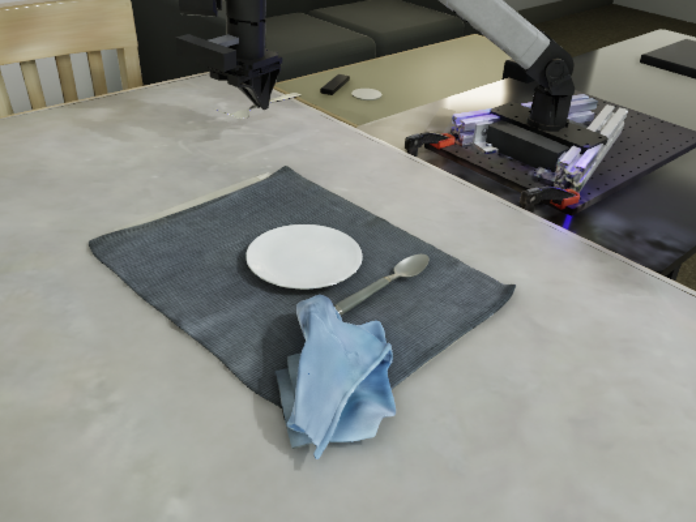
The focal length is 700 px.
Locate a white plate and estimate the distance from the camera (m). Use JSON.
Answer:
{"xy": [327, 255], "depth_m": 0.859}

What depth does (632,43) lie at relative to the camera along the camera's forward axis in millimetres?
1828

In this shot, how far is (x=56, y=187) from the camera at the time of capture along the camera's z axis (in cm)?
100.3

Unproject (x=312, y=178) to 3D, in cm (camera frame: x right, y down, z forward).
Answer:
(-5.3, -12.5, 105.6)

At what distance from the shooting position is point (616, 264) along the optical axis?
887 mm

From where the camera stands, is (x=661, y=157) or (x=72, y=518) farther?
(x=661, y=157)

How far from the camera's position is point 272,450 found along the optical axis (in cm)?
61.7

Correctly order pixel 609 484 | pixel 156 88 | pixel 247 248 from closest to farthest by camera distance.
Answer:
1. pixel 609 484
2. pixel 247 248
3. pixel 156 88

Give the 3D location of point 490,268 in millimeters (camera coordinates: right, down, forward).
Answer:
(178, 9, 870)

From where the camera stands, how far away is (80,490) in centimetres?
57.8

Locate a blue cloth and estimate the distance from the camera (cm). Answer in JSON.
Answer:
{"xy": [342, 354], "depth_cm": 66.7}

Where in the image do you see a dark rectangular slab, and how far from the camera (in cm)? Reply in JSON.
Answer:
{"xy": [682, 56], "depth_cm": 167.2}

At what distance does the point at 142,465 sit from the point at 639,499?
16.64 inches

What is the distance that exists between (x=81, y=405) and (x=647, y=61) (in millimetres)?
1536

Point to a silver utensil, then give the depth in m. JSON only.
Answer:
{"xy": [402, 268], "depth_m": 0.852}

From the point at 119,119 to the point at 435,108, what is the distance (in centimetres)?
59.3

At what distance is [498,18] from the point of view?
104.4 centimetres

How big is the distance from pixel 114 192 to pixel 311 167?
0.29 meters

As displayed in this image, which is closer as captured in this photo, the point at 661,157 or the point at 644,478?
the point at 644,478

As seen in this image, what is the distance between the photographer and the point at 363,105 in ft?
7.10

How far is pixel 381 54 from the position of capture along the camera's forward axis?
284.9 cm
